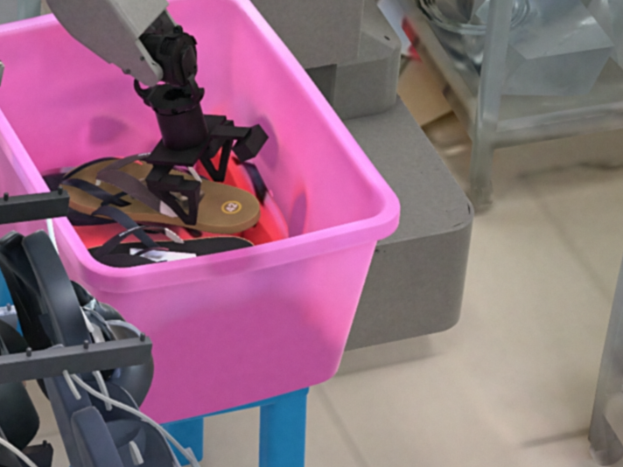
Point 407,184 appears at a camera distance of 5.1 m.
Relative to the camera, point 68,393 sits at a depth of 3.2 m.
The scene depth at point 239,157 is 4.4 m.
Comparing how far point 332,203 and point 423,111 are from the camera, the farther is point 423,111.
From the look of it, point 265,305 is 4.3 m from the camera.
The z-distance from the camera to point 438,204 is 5.1 m.
A string stretched from point 438,204 to point 332,203 would measure 0.7 m.
Point 265,305 lies at a distance from point 68,393 of about 1.1 m.
